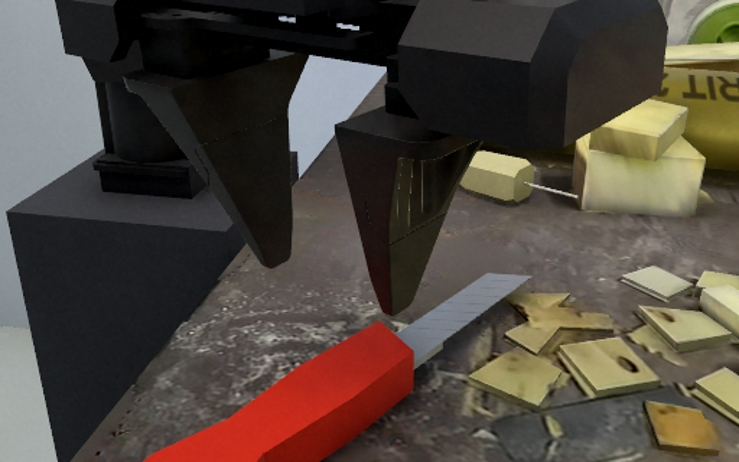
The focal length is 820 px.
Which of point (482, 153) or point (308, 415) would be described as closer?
point (308, 415)

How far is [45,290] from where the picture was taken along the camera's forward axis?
510mm

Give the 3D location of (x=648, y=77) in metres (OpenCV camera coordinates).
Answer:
(0.067, -0.037, 0.195)

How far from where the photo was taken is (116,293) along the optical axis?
49.9 cm

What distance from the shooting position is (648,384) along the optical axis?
322 mm

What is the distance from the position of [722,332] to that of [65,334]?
38.5cm

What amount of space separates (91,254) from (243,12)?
0.938 feet

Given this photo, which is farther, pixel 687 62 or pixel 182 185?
pixel 687 62

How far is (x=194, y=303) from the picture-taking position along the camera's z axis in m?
0.489

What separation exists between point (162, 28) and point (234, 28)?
0.086 feet

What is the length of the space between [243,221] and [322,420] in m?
0.072

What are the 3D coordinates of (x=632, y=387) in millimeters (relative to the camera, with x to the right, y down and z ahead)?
(103, 61, 321)

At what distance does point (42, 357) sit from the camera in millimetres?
533

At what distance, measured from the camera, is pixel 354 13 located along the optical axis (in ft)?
0.690

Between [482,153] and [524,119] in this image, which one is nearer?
[524,119]

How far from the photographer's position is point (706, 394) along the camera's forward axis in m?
0.318

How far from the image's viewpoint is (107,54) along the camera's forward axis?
25.7cm
